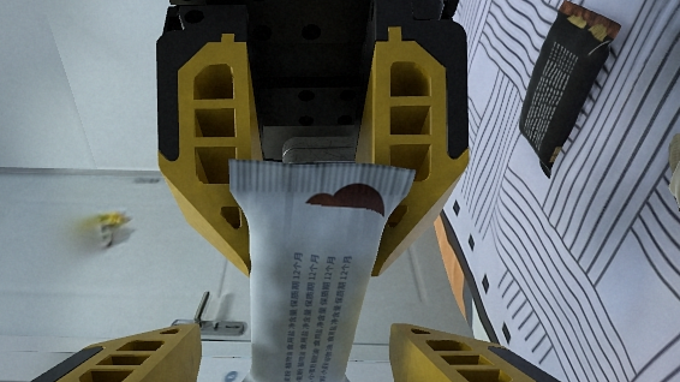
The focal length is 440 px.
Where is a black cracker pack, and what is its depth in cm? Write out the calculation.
Location: (571, 59)
Edges: (530, 145), (593, 12)
Size in pixels = sqrt((593 - 530)**2 + (145 - 12)**2) = 147 px
True size ~ 9.7 cm
Distance from the camera = focal length * true size / size in pixels = 440 * 9.7 / 147 = 29.0 cm
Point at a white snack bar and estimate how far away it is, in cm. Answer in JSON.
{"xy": [291, 334], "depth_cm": 13.2}
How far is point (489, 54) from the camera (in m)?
0.43
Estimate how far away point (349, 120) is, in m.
0.19
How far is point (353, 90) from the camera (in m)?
0.17
